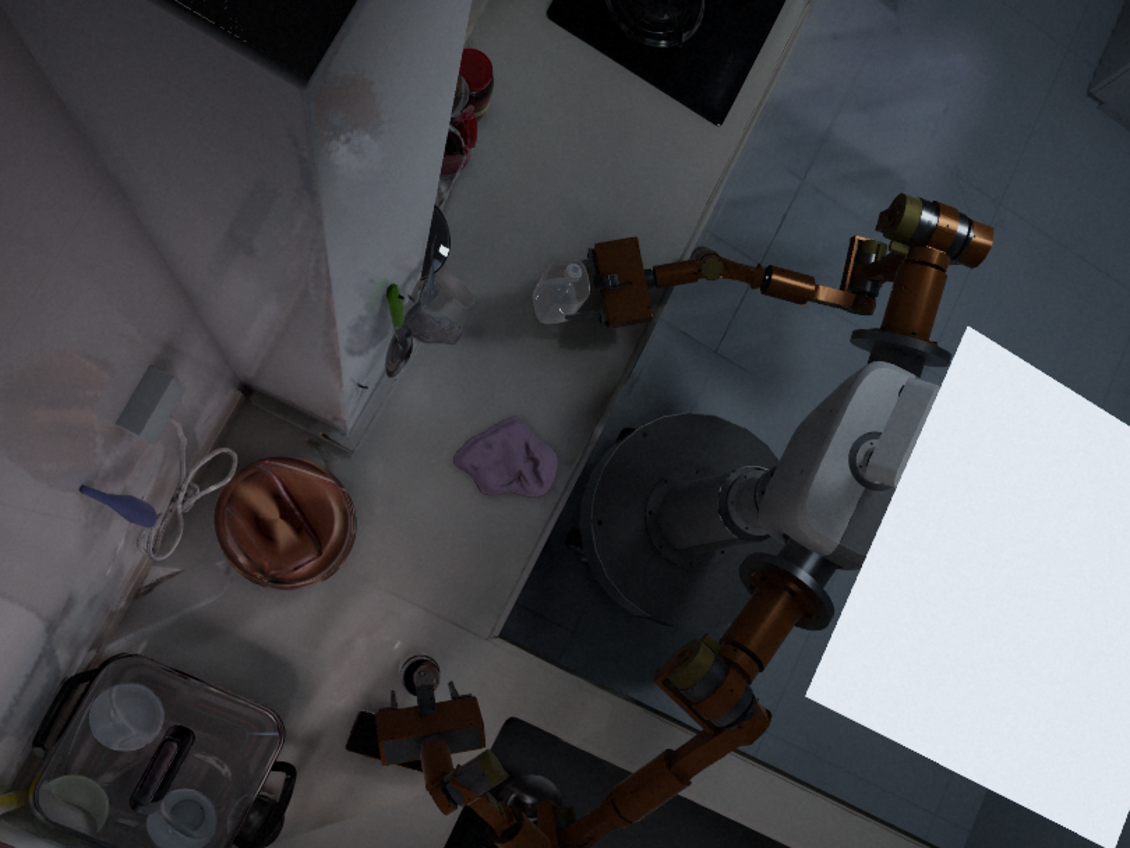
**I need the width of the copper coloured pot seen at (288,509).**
Something like 0.8 feet.

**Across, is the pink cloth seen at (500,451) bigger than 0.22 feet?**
Yes.

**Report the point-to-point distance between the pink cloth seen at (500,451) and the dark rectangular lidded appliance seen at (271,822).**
That's roughly 2.5 feet.

